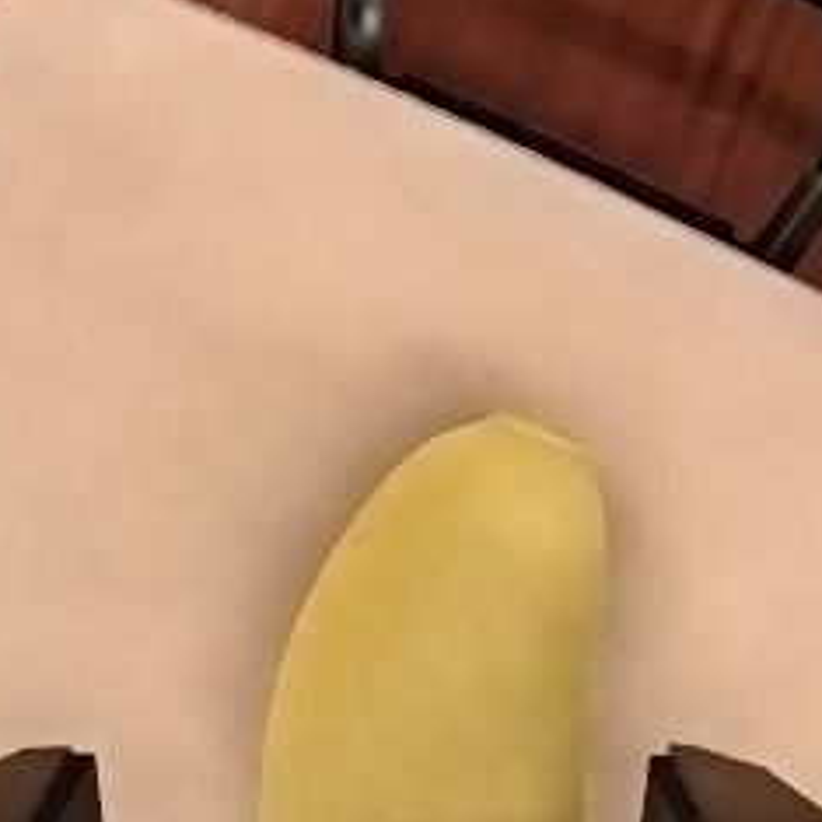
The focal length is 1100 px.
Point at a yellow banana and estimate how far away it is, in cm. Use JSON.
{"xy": [473, 746], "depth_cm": 9.0}
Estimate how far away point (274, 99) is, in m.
0.110
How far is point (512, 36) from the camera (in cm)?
20.7
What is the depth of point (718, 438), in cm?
11.5
